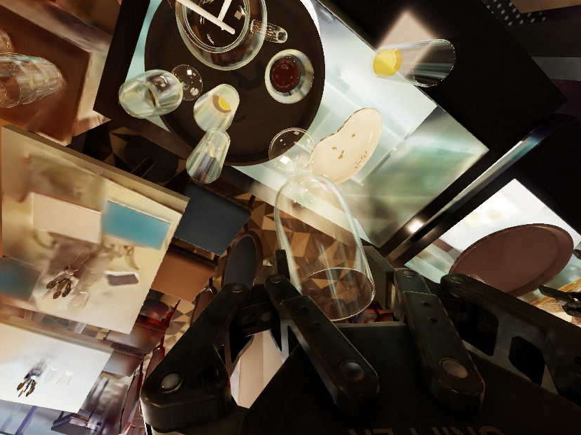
- From the camera, how far is the drinking glass at (291, 79) (centimeters)? A rough figure will do. Digits only.
= 47
- From the viewpoint of this shot, is the tall glass at (210, 118) under 20 centimeters away?
= Nope
- Is the stemmed glass at (321, 226) more than 9.3 centimeters from where the picture was taken?
= Yep
- What's the depth to point (228, 312) (centimeters)? A rough figure will do. Digits only.
= 10
- Of point (135, 237) and point (401, 430), is the latter farther from the camera?
= Nope
- If you measured from the camera, how much farther would point (229, 190) be than point (471, 350) (centimeters)? A rough figure will do. Digits only.
= 184
- Estimate how far from the lens point (233, 406) is. In centimeters, please. A rough figure will do. Digits only.
= 7
- How far are the tall glass at (210, 118) and the drinking glass at (291, 79) from each other (centimeters)? A rough figure will do. Digits only.
= 18
